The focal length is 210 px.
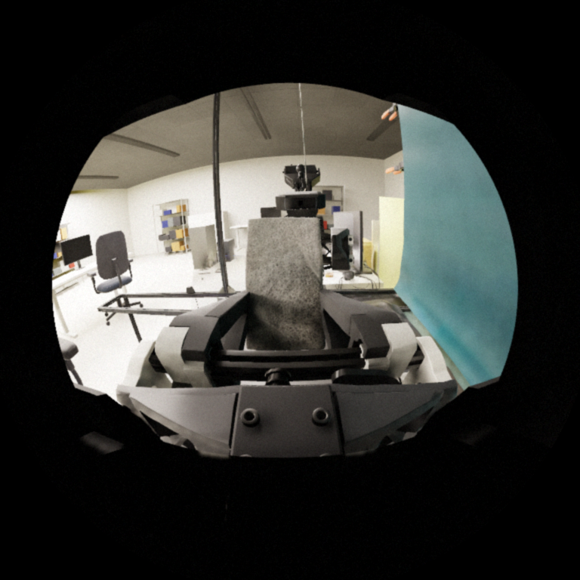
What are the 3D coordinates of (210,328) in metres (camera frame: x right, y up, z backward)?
(-0.034, -0.017, -0.086)

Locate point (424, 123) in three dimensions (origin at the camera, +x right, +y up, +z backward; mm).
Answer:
(422, 524, -419)

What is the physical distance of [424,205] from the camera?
54.3 centimetres

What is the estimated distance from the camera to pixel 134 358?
0.249 feet

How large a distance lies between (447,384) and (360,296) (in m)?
0.796

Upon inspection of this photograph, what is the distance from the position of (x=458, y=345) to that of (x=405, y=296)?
337 millimetres

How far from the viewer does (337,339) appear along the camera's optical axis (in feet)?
0.423

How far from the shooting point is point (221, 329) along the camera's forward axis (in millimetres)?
95

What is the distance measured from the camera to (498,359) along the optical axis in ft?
0.838

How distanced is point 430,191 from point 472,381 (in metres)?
0.538

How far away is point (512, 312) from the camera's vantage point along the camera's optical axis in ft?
0.769

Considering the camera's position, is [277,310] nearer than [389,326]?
No

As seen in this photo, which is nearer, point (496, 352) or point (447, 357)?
point (496, 352)

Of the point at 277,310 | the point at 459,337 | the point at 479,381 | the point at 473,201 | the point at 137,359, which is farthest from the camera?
the point at 459,337

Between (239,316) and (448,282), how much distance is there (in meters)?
0.574

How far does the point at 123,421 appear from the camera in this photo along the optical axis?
0.011 meters

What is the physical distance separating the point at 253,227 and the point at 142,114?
0.508 ft

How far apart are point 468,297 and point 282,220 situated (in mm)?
487

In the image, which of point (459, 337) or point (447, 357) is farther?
point (447, 357)

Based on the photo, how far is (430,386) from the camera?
63mm

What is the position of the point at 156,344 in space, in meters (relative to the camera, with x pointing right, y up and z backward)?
(-0.057, -0.024, -0.076)

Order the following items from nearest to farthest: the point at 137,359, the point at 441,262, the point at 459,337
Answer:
1. the point at 137,359
2. the point at 459,337
3. the point at 441,262

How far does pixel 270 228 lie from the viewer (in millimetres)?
159
